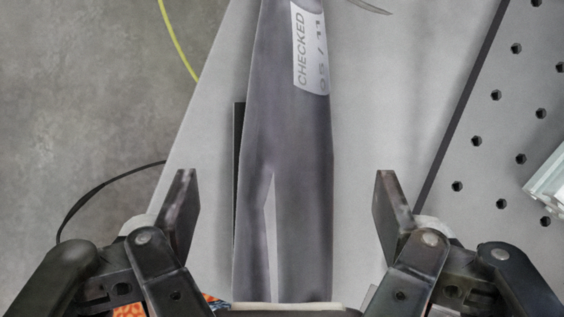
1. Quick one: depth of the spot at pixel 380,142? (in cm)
22.2 cm
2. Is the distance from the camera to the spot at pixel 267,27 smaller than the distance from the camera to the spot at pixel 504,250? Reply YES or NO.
NO
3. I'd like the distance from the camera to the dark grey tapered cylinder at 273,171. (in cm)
17.8 cm
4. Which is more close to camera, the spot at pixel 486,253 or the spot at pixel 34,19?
the spot at pixel 486,253
